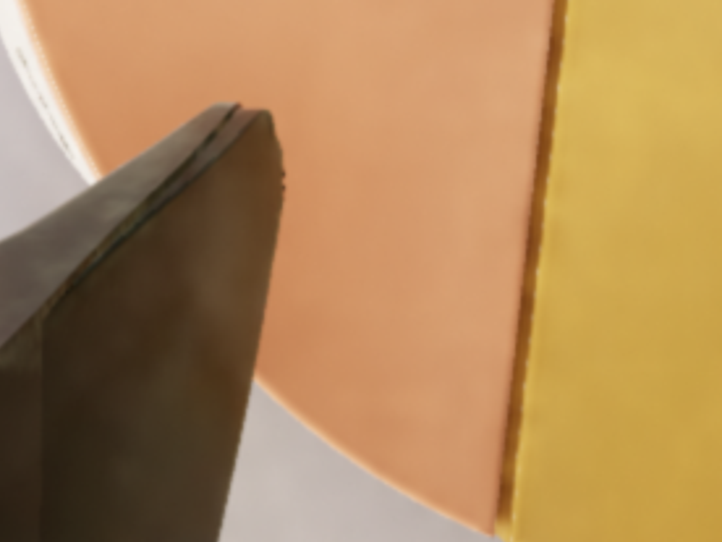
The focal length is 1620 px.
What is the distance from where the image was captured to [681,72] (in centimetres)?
21.8

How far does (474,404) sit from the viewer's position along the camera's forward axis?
0.717 ft

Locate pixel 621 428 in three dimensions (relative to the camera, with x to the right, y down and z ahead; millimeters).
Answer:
(36, 22, 224)

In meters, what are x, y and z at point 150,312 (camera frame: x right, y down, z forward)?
(-0.015, 0.003, 0.121)

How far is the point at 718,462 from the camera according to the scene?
0.228 m

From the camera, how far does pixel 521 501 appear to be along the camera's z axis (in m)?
0.222

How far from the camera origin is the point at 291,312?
0.211m

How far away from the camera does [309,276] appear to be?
0.211m

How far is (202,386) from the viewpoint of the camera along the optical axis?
0.442 ft

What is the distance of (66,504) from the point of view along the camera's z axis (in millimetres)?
107

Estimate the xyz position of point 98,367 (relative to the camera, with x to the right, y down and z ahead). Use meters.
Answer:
(-0.017, 0.006, 0.111)

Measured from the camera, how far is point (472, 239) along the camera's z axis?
0.705 ft

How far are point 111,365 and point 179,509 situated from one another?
21 mm
